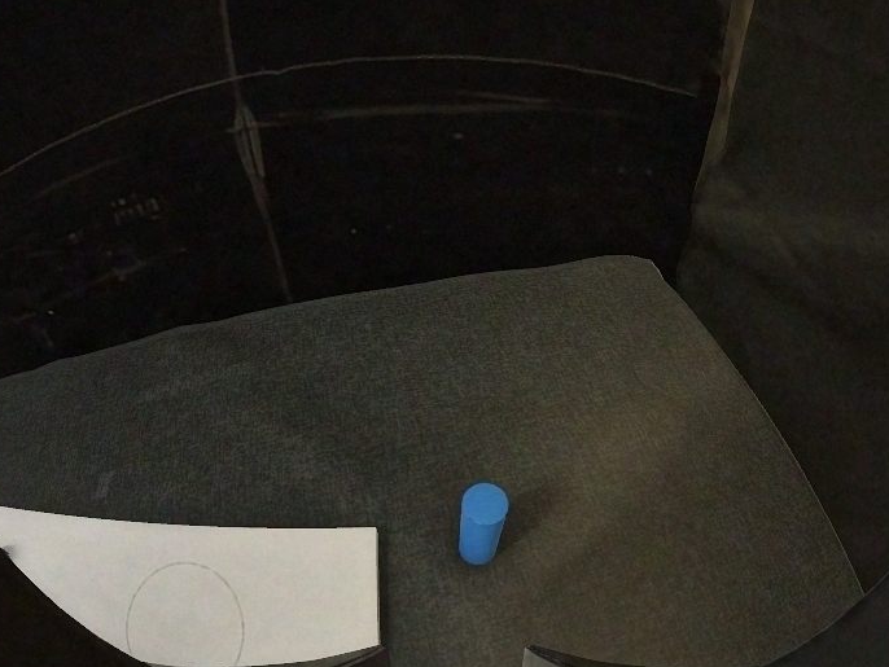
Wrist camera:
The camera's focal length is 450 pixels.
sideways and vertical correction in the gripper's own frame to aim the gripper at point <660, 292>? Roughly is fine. The alignment correction needed for point <660, 292> in the gripper's own frame is 15 cm to the right and 7 cm up.
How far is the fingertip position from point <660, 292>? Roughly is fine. About 29 cm straight-line.
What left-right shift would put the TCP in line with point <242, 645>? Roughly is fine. 9 cm to the left, roughly.
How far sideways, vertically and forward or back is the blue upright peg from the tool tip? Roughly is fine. Should be 1 cm to the right, 0 cm up and 6 cm forward.
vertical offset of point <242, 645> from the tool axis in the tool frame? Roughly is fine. The up/down offset of point <242, 645> from the tool axis, in the gripper's own frame, is 5 cm down.
